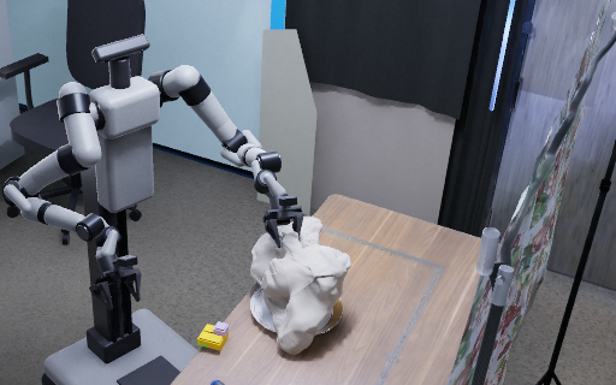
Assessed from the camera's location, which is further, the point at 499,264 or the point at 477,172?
the point at 477,172

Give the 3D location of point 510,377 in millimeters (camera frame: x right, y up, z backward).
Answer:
(824, -751, -3566)

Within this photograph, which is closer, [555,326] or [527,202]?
[527,202]

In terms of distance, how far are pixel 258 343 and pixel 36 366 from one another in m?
1.449

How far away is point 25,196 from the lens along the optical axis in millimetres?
2563

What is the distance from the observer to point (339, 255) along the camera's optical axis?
2.399m

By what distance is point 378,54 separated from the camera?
3.880 metres

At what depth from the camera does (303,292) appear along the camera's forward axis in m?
2.333

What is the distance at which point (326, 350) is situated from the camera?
7.741 feet

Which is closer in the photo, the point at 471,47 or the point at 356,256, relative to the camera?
the point at 356,256

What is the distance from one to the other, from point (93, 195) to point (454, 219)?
6.450 ft

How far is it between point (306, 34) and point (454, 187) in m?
0.990

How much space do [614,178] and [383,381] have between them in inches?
79.20

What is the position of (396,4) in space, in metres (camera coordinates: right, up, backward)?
(0.377, 0.802, -3.738)

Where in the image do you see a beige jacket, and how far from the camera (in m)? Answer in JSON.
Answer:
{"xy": [297, 273], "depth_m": 2.354}

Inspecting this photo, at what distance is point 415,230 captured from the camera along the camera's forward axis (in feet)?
9.406

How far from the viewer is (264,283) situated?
7.831 feet

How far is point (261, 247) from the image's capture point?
2.491 metres
